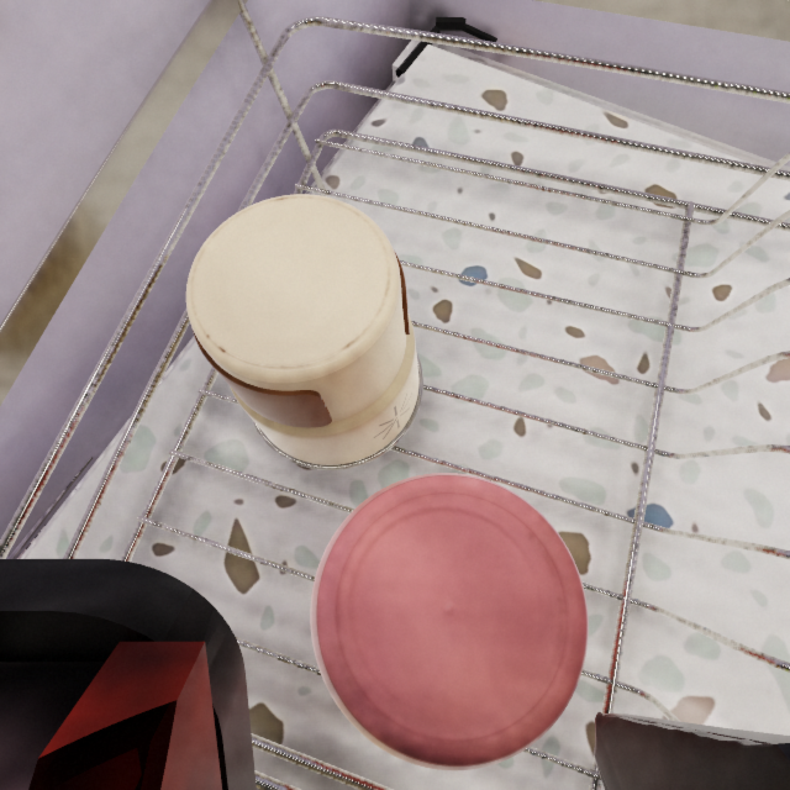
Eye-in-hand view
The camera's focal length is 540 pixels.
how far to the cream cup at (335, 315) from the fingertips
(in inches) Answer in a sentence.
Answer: Measured at the fingertips, my distance to the cream cup at (335, 315) is 3.9 in.
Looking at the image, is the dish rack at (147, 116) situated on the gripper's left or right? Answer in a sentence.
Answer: The dish rack at (147, 116) is positioned to the gripper's left.
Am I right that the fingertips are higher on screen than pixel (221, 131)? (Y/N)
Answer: N.
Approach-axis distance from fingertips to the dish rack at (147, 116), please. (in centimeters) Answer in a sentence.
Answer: Depth-wise, along the approach, the dish rack at (147, 116) lies in front of the fingers by 10.6 cm.
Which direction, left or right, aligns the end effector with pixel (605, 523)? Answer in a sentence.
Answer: With respect to the fingers, pixel (605, 523) is located on the right.
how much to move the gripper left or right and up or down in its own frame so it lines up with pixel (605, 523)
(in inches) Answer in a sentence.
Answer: To center pixel (605, 523) on the tool axis, the gripper moves 3.6 in to the right and 0.8 in down.
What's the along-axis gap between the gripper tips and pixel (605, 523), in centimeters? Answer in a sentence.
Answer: Along the tool axis, pixel (605, 523) sits beyond the tool tip by 11.7 cm.
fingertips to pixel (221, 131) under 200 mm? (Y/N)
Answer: N.
